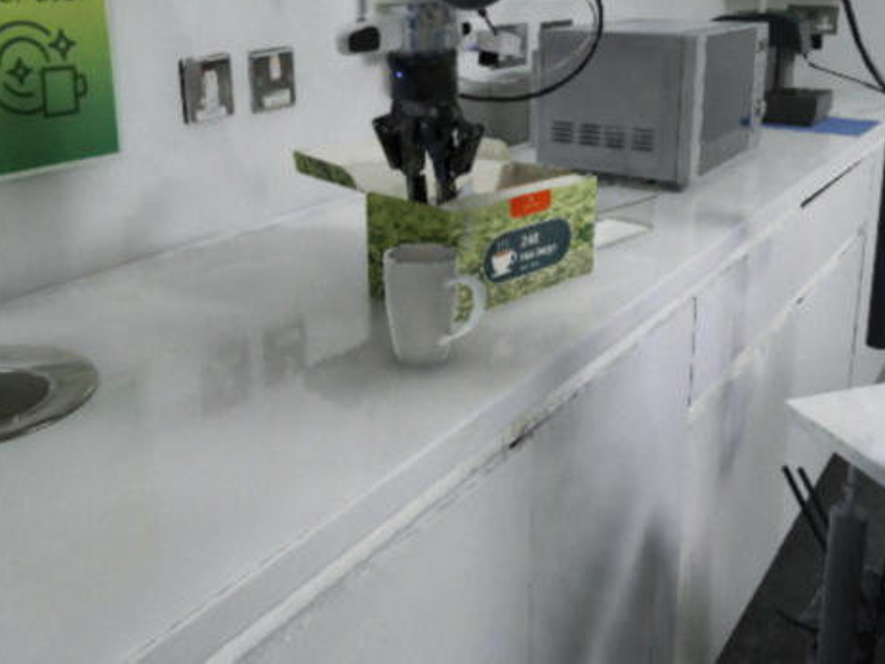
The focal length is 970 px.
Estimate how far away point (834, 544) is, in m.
1.127
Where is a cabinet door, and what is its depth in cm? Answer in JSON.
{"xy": [584, 592], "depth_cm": 108.1}
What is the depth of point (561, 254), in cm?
113.3
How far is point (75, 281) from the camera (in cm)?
114.3
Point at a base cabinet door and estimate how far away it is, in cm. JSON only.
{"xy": [729, 502], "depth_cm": 157.4}
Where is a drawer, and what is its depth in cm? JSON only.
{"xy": [720, 313], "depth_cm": 138.1}
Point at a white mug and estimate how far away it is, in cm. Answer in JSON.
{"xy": [430, 321], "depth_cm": 89.3}
